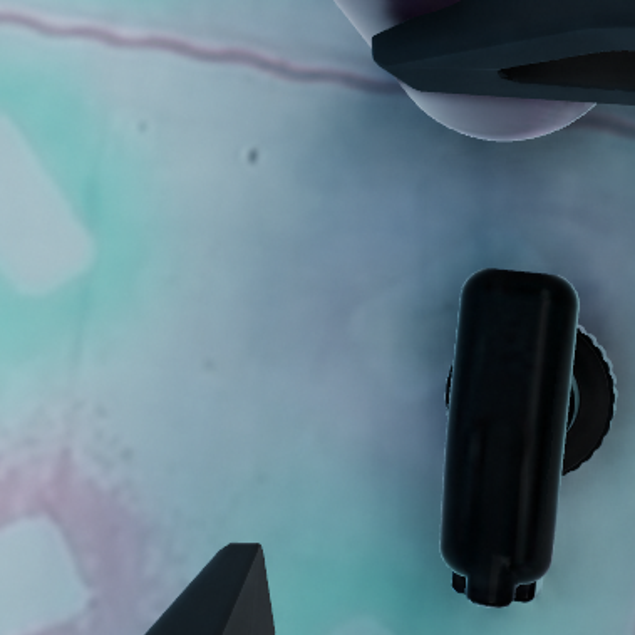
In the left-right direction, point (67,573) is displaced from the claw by 3 in to the left.
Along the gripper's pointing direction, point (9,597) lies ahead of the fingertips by 3 in.
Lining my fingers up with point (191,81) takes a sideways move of 2 in to the left.
